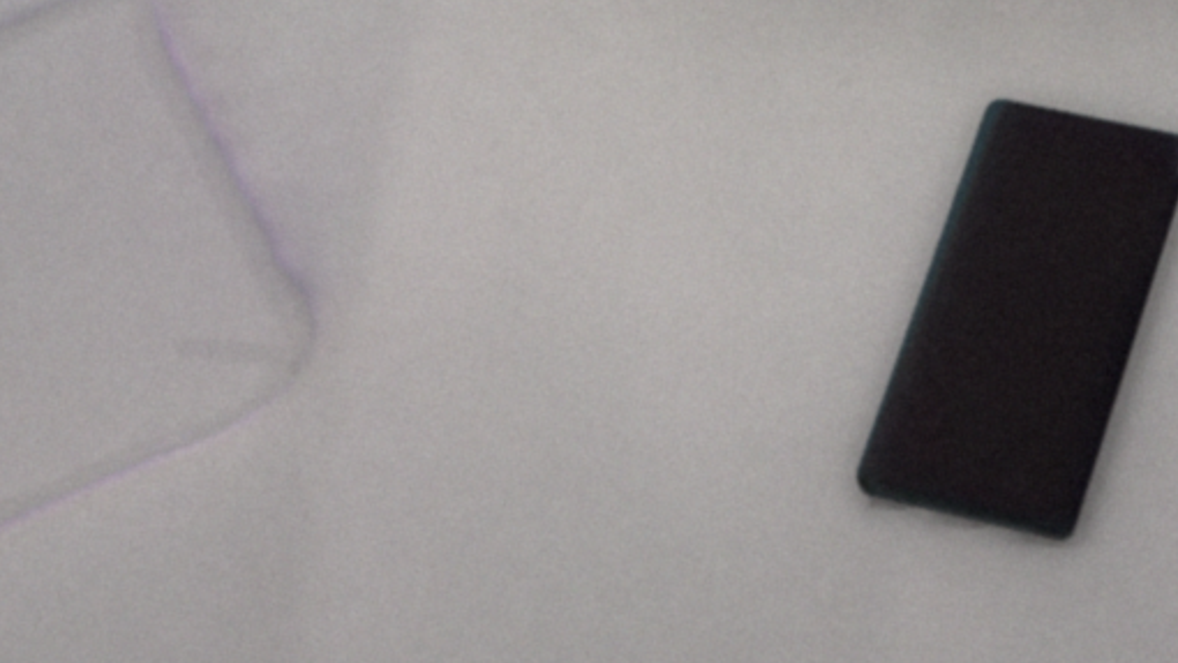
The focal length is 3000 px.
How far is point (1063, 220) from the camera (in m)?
0.983
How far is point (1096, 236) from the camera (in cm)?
97.9
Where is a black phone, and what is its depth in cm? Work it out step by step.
Location: (1038, 403)
Endpoints: (924, 283), (1133, 349)
Span in the image = sqrt((1133 - 924)^2 + (349 - 283)^2) = 219 px
Physical span: about 7.2 cm
Depth = focal length * physical span / span in the image = 3000 * 7.2 / 219 = 98.6 cm
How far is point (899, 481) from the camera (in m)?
0.943
